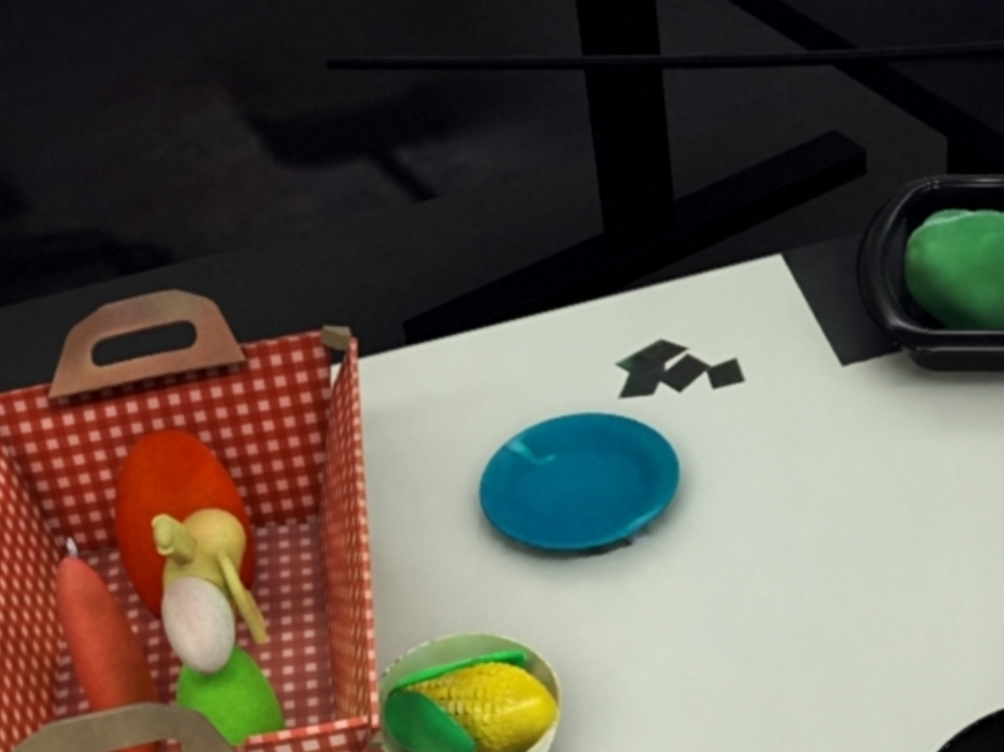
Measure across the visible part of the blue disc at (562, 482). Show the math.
Physical span ≈ 9.8 cm
Edge pixels: (480, 493), (678, 468)
Apparent span = √((678 − 480)² + (493 − 468)²) = 200 px
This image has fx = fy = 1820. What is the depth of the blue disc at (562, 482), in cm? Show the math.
Depth = focal length × physical span / apparent span = 1820 × 9.8 / 200 = 89.2 cm
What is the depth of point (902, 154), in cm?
242.8
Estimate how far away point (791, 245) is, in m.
2.318
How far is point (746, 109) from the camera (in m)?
2.572
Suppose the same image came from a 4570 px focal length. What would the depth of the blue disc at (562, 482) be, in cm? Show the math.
Depth = focal length × physical span / apparent span = 4570 × 9.8 / 200 = 223.9 cm
